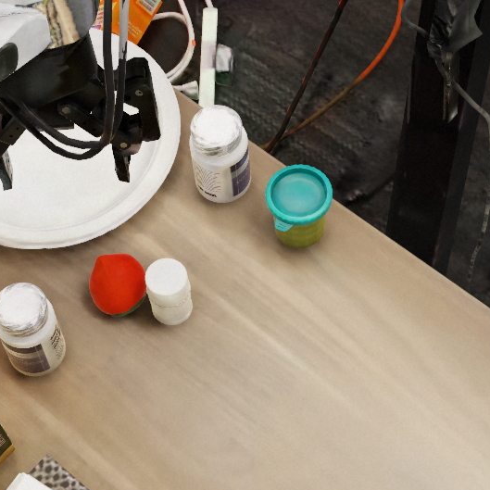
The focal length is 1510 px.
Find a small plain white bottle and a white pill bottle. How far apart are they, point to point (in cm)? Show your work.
Small plain white bottle: pixel (169, 317), depth ~ 117.6 cm
White pill bottle: pixel (40, 359), depth ~ 115.7 cm
Offset in the image plane ~ 10.4 cm
Depth offset = 117.6 - 115.7 = 1.9 cm
Straight-line distance = sqrt(offset in the image plane**2 + depth offset**2) = sqrt(10.4**2 + 1.9**2) = 10.6 cm
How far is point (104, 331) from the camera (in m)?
1.194
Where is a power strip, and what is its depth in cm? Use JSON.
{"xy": [223, 56], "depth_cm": 252.2}
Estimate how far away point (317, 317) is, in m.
1.175
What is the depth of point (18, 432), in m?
1.165
